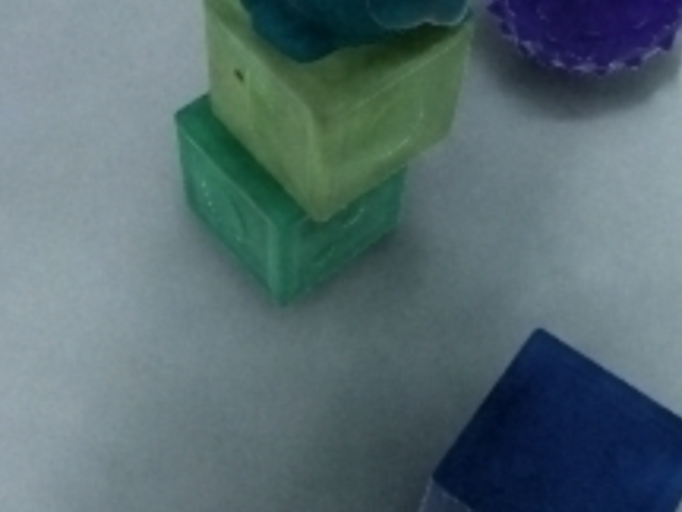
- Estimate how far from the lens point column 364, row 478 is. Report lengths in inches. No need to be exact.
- 13 in.
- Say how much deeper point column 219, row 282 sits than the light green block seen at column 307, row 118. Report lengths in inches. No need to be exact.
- 3 in.
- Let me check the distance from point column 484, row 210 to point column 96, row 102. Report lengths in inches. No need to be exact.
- 6 in.
